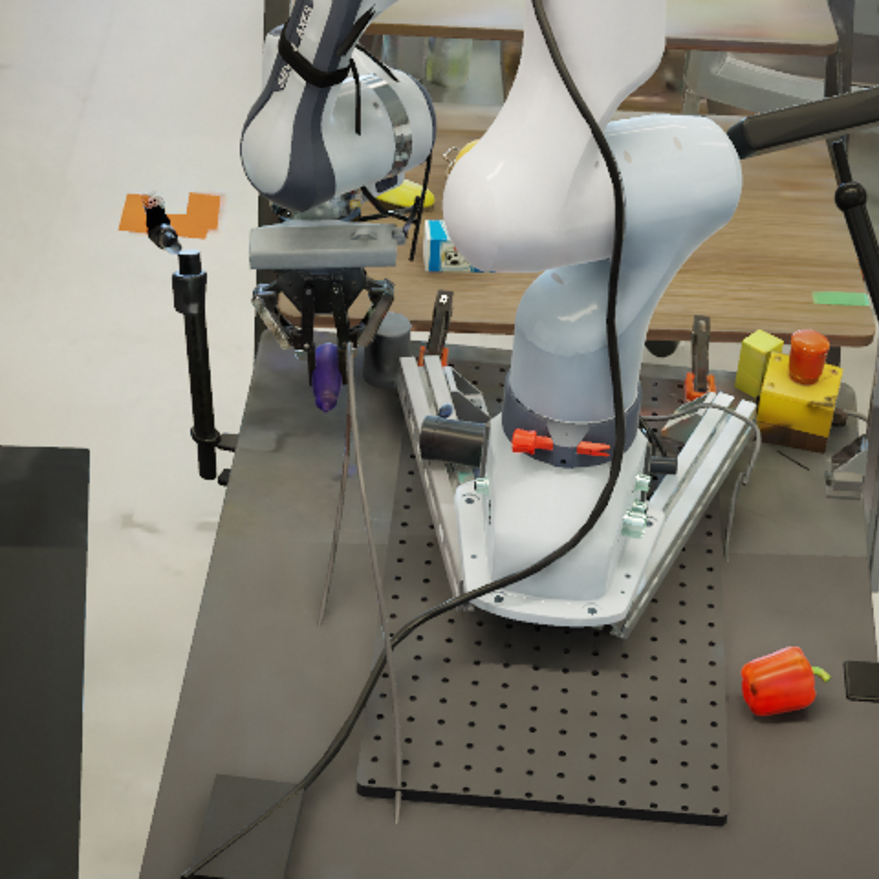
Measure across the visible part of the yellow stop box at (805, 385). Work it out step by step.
True size ~ 11.6 cm
Edges: (794, 448), (815, 331)
Apparent size = sqrt((815 - 794)**2 + (448 - 331)**2) = 119 px
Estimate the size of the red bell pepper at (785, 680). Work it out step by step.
True size ~ 7.0 cm
Edges: (743, 696), (819, 668)
Apparent size = sqrt((819 - 743)**2 + (696 - 668)**2) = 81 px
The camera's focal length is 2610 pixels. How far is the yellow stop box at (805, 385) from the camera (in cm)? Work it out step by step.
Depth = focal length * true size / apparent size = 2610 * 11.6 / 119 = 254.4 cm
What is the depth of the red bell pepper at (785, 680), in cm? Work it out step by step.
Depth = focal length * true size / apparent size = 2610 * 7.0 / 81 = 225.6 cm
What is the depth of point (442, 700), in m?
2.20
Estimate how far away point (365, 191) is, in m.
2.30
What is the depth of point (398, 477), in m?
2.44
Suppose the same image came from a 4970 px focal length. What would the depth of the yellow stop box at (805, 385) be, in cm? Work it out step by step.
Depth = focal length * true size / apparent size = 4970 * 11.6 / 119 = 484.5 cm
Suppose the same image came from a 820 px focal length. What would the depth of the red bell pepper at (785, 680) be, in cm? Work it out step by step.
Depth = focal length * true size / apparent size = 820 * 7.0 / 81 = 70.9 cm
